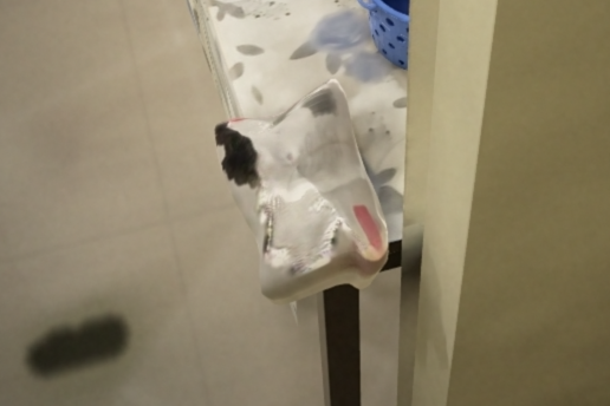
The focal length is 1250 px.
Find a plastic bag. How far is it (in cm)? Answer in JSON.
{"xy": [289, 197], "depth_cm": 114.0}
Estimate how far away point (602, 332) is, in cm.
124.1
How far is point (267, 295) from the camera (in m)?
1.111
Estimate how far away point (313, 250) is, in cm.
111.3
